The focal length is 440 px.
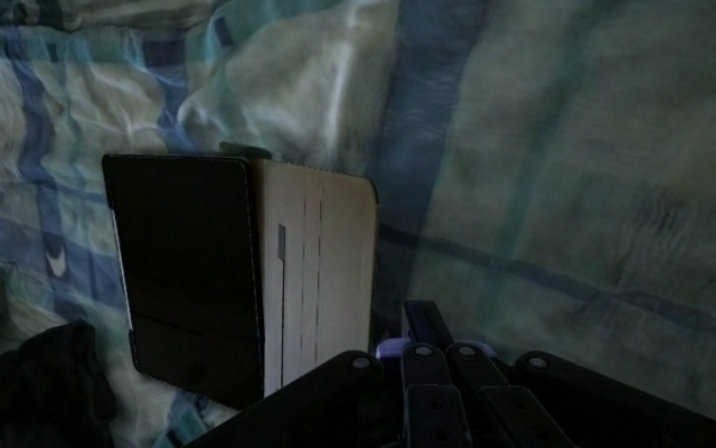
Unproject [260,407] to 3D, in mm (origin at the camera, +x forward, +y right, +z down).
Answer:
(98, -22, 41)

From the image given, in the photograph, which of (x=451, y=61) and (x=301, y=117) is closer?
(x=451, y=61)

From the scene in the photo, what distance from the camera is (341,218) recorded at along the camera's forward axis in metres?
0.26

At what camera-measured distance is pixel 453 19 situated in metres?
0.28

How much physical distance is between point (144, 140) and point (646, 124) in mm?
459

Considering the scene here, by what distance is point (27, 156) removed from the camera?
0.59 m

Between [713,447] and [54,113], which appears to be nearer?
[713,447]

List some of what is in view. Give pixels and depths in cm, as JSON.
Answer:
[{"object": "tablet", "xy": [228, 286], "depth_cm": 46.7}]

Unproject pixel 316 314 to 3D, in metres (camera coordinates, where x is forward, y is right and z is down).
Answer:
(0.302, -0.029, 0.062)

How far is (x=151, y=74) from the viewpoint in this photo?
0.43m

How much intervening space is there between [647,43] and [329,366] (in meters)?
0.24

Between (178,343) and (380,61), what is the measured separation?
40.9 cm

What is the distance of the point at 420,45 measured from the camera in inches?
11.89

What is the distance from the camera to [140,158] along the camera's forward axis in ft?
1.61

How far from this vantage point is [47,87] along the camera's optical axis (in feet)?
1.79

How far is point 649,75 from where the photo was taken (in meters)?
0.24

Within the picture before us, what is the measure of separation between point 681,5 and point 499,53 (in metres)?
0.09

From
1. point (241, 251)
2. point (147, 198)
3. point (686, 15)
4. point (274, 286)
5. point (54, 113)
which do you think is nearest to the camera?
point (686, 15)
